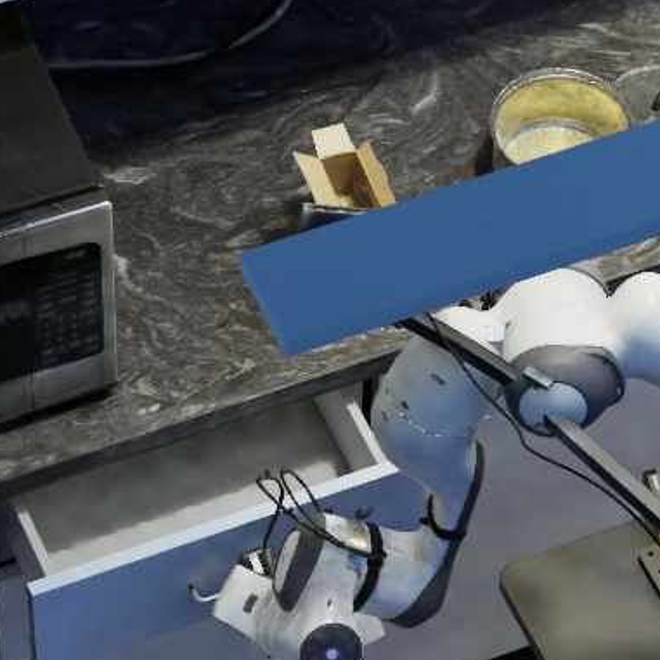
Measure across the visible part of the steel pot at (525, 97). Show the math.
True size ≈ 16.7 cm
Opposite edges: (488, 129), (617, 88)
Apparent size = √((617 - 488)² + (129 - 88)²) = 135 px
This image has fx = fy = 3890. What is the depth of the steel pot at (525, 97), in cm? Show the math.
Depth = focal length × true size / apparent size = 3890 × 16.7 / 135 = 481.2 cm
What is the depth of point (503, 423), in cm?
476.4
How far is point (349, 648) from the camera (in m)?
4.131
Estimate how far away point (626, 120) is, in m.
4.651
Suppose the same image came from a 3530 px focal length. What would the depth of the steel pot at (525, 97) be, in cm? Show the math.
Depth = focal length × true size / apparent size = 3530 × 16.7 / 135 = 436.7 cm
